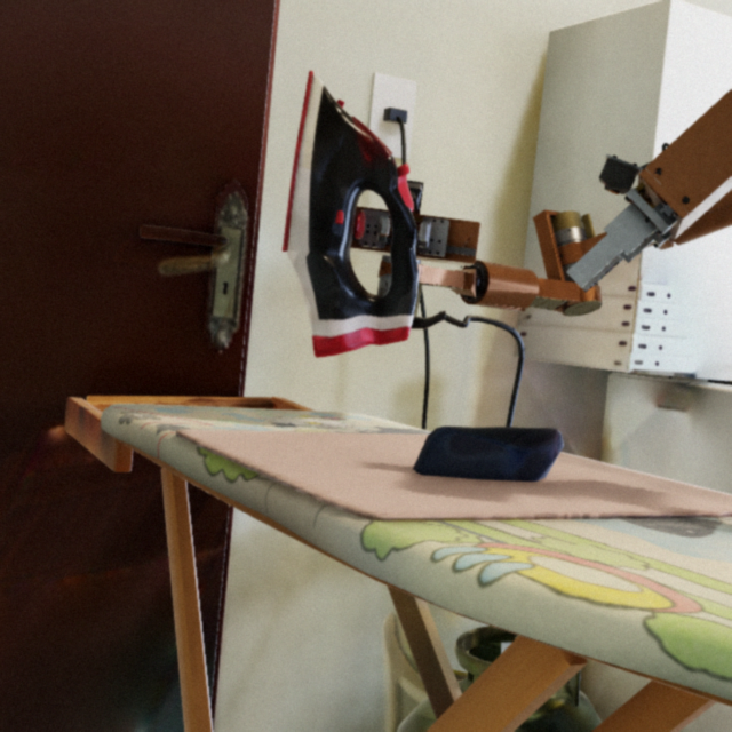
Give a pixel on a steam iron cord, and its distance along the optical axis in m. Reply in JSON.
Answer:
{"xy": [520, 359], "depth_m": 1.141}

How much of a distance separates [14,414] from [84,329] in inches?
5.32

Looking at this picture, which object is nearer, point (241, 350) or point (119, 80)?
point (119, 80)

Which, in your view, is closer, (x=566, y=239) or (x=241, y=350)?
(x=241, y=350)

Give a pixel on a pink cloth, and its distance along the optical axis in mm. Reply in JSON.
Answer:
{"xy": [367, 482], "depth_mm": 741}

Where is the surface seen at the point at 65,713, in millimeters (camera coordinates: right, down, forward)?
(-388, 448, 1403)

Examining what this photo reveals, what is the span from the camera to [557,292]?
149.7 cm

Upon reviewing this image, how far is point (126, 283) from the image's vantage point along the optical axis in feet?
4.55

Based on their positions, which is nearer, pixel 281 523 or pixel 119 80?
pixel 281 523

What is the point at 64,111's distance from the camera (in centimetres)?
134.1

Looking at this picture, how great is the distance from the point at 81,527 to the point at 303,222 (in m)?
0.59

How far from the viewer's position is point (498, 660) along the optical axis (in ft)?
2.05

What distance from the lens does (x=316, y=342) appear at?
1.04 metres

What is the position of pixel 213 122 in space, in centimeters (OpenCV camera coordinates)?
(-19.9, -31.6, 141.2)

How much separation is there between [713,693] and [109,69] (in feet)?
3.71

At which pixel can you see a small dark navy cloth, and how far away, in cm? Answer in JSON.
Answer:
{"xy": [455, 443], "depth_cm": 81.1}

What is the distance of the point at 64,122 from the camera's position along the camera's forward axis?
134.2 cm

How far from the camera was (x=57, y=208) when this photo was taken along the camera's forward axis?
1347mm

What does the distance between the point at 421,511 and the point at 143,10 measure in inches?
37.35

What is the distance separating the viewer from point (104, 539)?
140.3 cm
